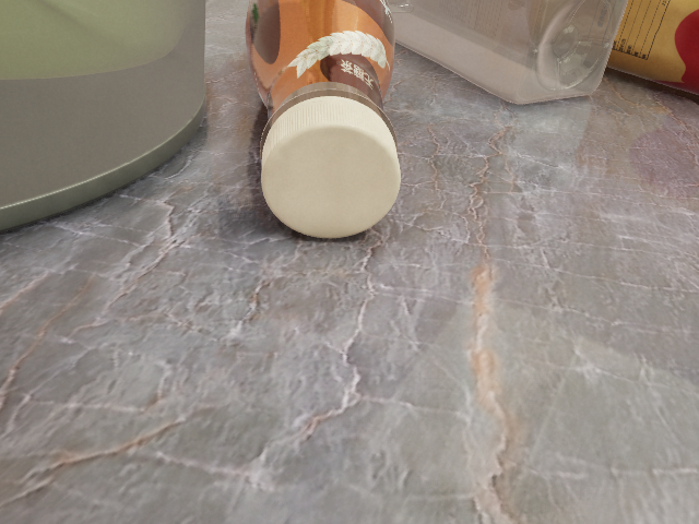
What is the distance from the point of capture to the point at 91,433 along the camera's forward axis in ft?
0.361

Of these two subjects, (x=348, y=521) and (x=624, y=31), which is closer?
(x=348, y=521)

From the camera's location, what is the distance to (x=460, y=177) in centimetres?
21.0

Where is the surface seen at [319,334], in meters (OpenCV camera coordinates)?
(-0.007, 0.017, 0.137)

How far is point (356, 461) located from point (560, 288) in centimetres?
8.1

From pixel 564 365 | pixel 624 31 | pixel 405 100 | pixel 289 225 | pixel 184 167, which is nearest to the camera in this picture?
pixel 564 365

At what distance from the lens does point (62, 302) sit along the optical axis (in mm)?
139

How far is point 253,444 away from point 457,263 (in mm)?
80

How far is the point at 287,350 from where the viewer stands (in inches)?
5.20

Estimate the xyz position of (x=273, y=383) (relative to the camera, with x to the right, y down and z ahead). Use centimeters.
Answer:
(-1.6, 2.5, 12.4)

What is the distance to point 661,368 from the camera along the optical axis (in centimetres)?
13.8

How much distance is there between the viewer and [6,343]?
12.7 centimetres

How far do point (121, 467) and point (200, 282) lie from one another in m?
0.054

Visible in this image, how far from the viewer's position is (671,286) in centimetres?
16.6

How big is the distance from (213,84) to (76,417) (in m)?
0.185

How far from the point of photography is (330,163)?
152 mm

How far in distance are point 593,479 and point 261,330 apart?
0.248 ft

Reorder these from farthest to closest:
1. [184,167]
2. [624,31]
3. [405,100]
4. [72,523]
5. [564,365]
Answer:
[624,31]
[405,100]
[184,167]
[564,365]
[72,523]

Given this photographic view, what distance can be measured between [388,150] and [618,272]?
7.7cm

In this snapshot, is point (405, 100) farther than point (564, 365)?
Yes

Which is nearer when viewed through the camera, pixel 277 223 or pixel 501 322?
pixel 501 322

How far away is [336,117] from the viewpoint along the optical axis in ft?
0.482

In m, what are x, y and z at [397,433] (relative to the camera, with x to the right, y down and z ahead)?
(0.009, 0.034, 0.116)
